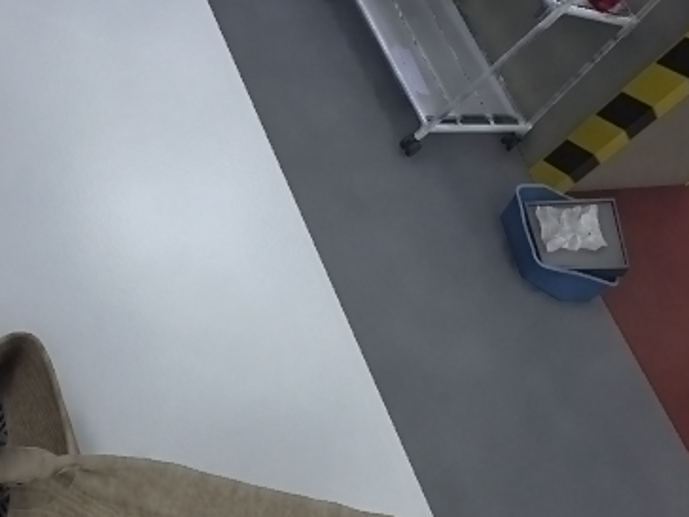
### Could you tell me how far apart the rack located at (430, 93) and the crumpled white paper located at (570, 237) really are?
About 48.8 centimeters.

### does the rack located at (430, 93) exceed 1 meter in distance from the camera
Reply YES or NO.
YES.

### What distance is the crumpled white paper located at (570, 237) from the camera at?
About 208.4 centimeters.

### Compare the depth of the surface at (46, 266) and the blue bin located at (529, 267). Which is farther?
The blue bin located at (529, 267).

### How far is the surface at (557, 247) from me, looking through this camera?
About 207.5 centimeters.

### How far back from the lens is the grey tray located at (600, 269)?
About 206.4 centimeters.

